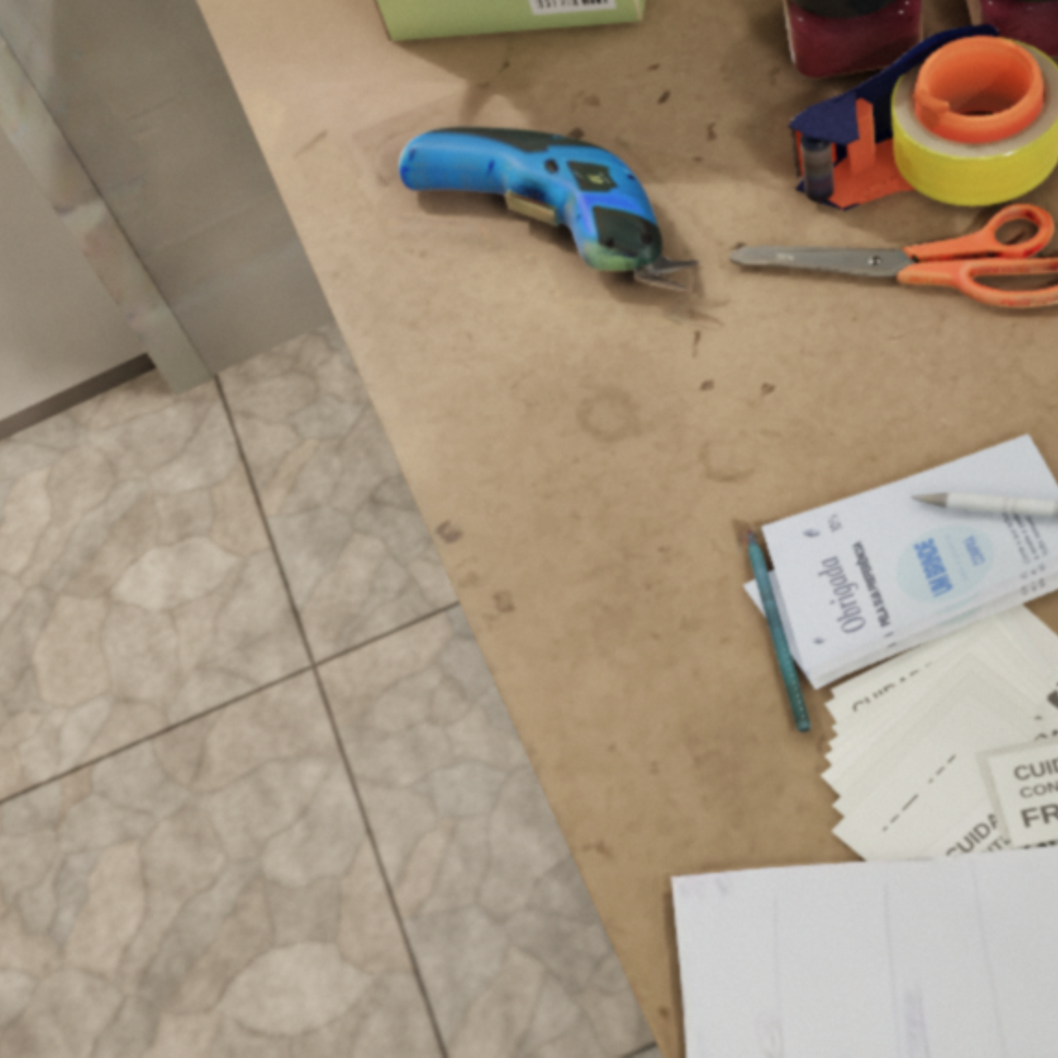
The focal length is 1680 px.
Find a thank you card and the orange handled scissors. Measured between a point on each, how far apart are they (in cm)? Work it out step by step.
Thank you card: at (853, 543), depth ≈ 92.0 cm
Orange handled scissors: at (992, 258), depth ≈ 99.8 cm
Offset across the image ≈ 19.5 cm
Depth offset = 99.8 - 92.0 = 7.8 cm
Straight-line distance = sqrt(offset across the image^2 + depth offset^2) = sqrt(19.5^2 + 7.8^2) = 21.0 cm
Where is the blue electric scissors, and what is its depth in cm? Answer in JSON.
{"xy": [506, 156], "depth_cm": 108.3}
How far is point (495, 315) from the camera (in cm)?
106.6
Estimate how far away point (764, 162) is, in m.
1.088
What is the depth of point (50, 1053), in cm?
188.7
